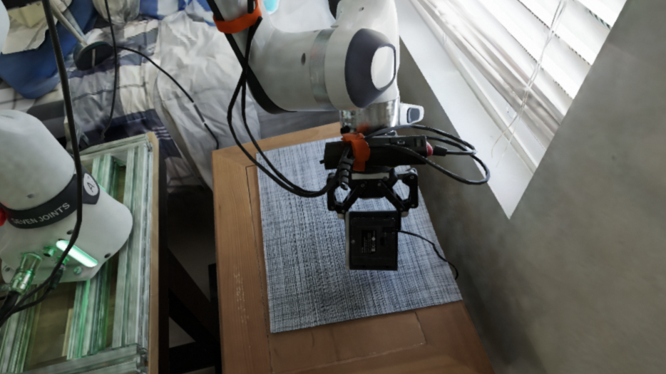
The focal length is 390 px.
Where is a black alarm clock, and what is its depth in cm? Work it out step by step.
Position in the image: (369, 232)
Opposite edges: (371, 210), (371, 269)
Size in the image = 269 - 210 = 59 px
True size ≈ 9.8 cm
Distance = focal length · true size / size in the image = 390 · 9.8 / 59 = 64.8 cm
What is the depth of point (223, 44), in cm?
116.7
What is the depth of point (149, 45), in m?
1.207
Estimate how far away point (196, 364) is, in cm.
117.7
